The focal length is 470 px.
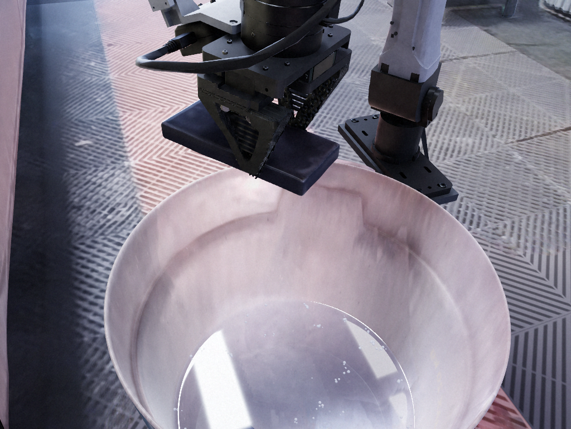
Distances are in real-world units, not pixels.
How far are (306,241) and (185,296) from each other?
0.152 meters

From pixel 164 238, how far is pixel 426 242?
0.853 ft

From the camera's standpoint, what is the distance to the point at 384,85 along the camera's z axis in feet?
1.901

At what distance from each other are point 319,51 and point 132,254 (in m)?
0.230

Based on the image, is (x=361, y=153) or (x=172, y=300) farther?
(x=361, y=153)

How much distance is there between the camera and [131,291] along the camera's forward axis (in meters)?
0.409

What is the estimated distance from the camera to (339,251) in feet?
1.807

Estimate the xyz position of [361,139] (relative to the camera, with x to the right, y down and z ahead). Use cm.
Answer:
(11.4, -11.2, 70.6)

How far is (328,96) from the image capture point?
1.267 feet

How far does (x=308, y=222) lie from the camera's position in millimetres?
536

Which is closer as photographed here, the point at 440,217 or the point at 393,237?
the point at 440,217

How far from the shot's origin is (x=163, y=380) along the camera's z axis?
47.2 cm

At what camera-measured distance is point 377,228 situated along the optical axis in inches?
20.19

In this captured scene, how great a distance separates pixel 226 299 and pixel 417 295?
0.226 metres

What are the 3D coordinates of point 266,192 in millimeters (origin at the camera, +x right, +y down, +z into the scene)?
(-21, -24, 511)

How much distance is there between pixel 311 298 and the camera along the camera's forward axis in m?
0.610

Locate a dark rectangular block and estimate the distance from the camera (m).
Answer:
[291,154], 0.380 m

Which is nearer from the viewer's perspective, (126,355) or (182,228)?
(126,355)
